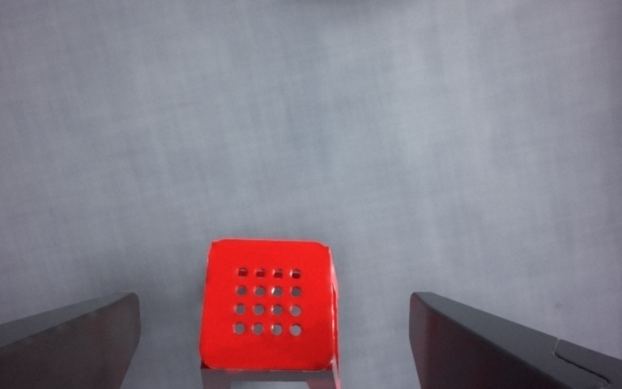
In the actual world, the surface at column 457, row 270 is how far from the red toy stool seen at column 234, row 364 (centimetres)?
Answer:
The distance is about 7 centimetres.
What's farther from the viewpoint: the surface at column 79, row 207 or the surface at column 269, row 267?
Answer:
That would be the surface at column 79, row 207.
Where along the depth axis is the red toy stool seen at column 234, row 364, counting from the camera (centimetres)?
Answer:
I'd say 8 centimetres.
